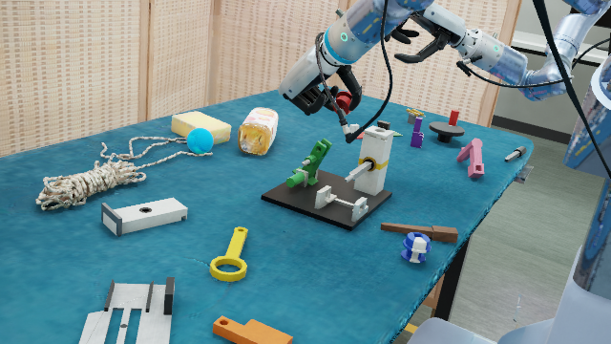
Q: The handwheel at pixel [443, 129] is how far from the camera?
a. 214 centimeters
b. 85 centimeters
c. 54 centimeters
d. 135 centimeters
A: d
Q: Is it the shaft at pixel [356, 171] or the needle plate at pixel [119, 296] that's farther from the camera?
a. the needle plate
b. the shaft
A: b
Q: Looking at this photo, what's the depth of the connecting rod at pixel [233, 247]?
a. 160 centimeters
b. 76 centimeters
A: b
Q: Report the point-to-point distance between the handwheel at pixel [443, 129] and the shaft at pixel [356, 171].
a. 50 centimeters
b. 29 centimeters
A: a
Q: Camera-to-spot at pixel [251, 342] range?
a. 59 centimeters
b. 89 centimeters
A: a
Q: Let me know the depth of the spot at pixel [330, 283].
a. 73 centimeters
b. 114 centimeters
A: a
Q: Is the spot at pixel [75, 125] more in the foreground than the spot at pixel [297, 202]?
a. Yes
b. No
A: b
